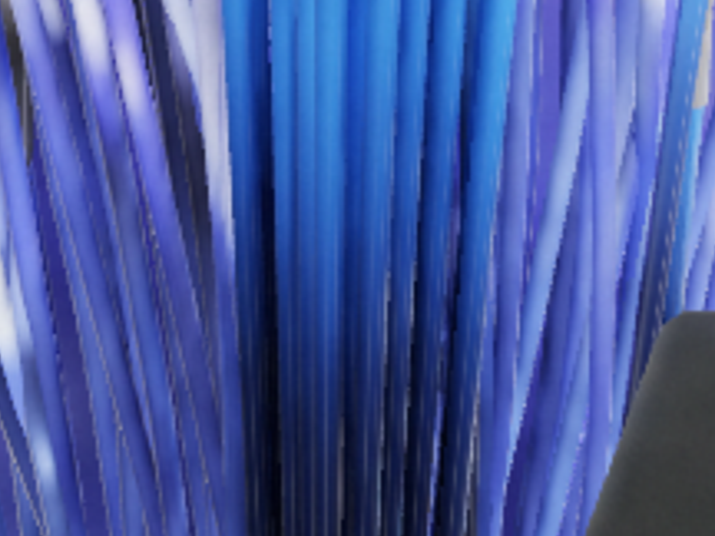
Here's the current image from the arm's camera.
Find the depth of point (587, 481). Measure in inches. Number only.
4.7
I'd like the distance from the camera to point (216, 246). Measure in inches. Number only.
4.4
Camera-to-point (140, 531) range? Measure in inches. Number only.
4.9
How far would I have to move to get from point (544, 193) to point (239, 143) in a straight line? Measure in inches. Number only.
1.1
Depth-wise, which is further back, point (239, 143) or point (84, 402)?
point (84, 402)
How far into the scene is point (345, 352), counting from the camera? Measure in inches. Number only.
4.0
